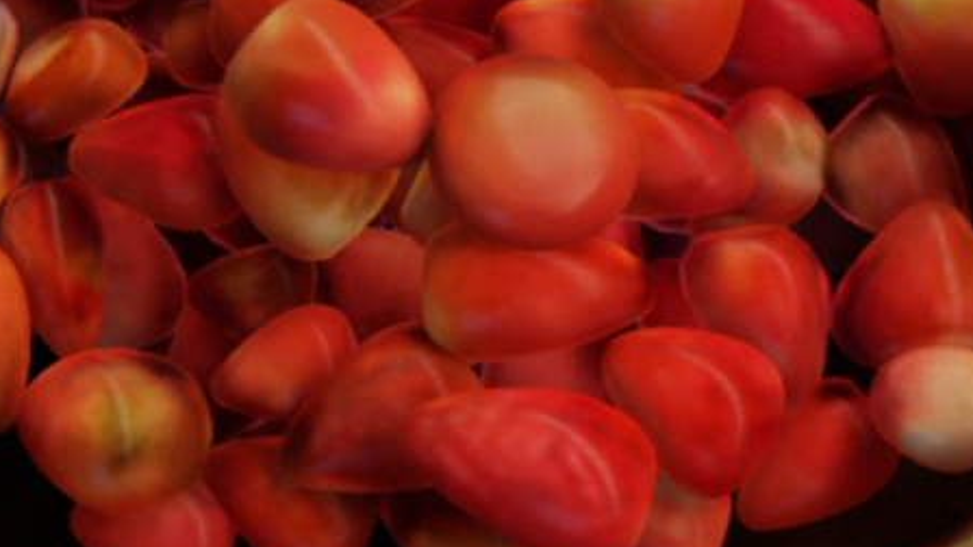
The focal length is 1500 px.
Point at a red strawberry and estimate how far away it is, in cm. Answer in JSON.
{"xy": [537, 159], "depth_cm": 19.0}
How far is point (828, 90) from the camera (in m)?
0.230
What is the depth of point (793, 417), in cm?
20.9
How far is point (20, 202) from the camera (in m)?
0.230
